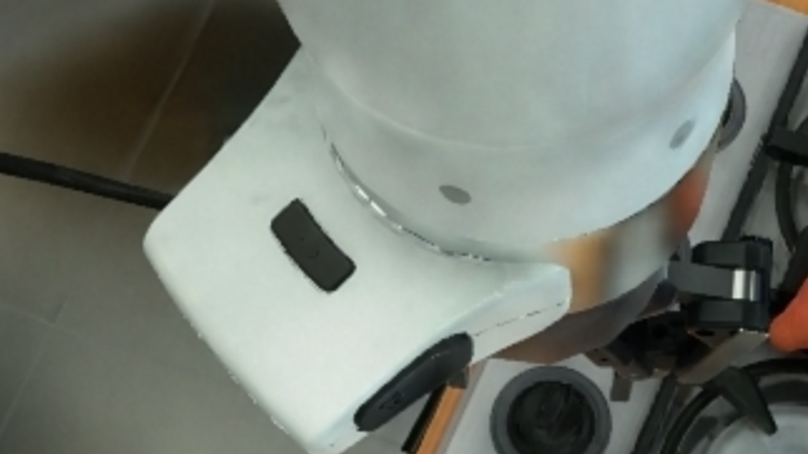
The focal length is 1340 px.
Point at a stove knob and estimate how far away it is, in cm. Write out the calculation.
Location: (565, 417)
Edges: (506, 422), (594, 422)
Size in the image = 594 - 506 = 88 px
Real size ≈ 3.6 cm
Depth = focal length * real size / size in the image = 1340 * 3.6 / 88 = 54.8 cm
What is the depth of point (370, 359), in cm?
27.8
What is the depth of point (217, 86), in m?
1.259
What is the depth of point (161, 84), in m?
1.260
